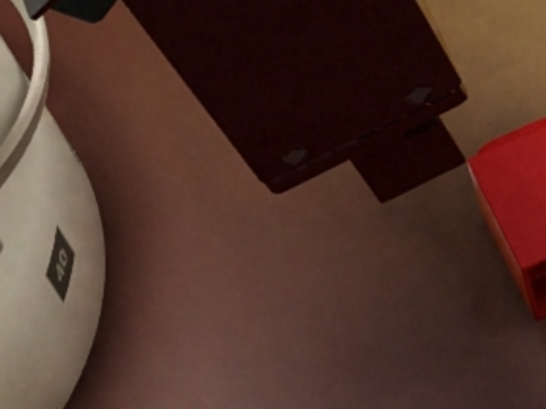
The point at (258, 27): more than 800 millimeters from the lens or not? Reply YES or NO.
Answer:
NO
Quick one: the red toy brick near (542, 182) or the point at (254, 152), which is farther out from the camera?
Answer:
The red toy brick near (542, 182), I'd say.
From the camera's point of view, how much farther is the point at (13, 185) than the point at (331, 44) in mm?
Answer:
My estimate is 198 millimeters.
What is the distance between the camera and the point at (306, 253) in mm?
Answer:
Somewhere near 734 millimeters.
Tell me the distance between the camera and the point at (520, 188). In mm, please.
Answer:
692 millimeters.
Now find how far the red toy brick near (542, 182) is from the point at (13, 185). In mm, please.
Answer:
Estimated: 141 millimeters.
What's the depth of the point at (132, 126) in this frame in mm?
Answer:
767 millimeters, roughly.
